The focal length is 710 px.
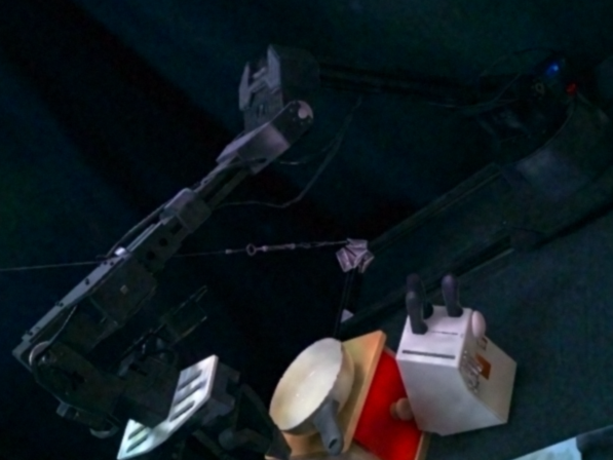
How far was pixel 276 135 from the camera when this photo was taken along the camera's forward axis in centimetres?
62.8

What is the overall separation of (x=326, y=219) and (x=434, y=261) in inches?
9.18

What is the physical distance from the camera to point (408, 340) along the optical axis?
2.324 feet

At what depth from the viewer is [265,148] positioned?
24.91 inches

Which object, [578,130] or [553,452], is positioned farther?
[578,130]

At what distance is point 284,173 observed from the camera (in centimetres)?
116.0

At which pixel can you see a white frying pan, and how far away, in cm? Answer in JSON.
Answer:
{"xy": [324, 380], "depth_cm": 82.8}

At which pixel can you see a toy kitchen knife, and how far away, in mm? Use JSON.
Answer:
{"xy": [415, 316], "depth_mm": 691}

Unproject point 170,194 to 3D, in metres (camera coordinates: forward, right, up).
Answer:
(1.027, -0.197, 0.051)

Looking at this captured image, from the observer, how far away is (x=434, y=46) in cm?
100.7

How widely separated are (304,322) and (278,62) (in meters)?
0.531

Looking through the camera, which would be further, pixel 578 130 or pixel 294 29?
pixel 294 29

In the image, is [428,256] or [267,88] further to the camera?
[428,256]

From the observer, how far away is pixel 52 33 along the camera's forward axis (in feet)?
3.373

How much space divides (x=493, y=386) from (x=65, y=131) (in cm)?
63.6

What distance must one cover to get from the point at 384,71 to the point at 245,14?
33.5 cm

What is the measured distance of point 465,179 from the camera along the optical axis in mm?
1143

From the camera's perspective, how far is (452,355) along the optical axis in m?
0.682

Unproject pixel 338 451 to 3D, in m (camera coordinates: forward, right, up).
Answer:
(0.649, 0.029, -0.204)
